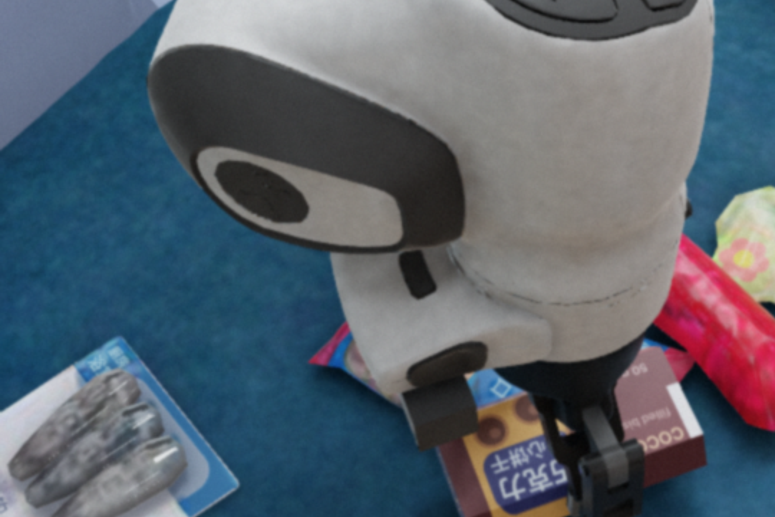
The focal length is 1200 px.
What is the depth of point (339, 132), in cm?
35.5
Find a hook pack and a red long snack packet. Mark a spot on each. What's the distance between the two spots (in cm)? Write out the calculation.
Hook pack: pixel (65, 496), depth ~ 67.2 cm
Red long snack packet: pixel (741, 349), depth ~ 65.5 cm
Difference across the image ~ 38.2 cm
Depth difference = 67.2 - 65.5 = 1.7 cm
Distance = sqrt(difference across the image**2 + depth difference**2) = sqrt(38.2**2 + 1.7**2) = 38.2 cm
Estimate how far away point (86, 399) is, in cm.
68.9
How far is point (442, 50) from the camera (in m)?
0.33
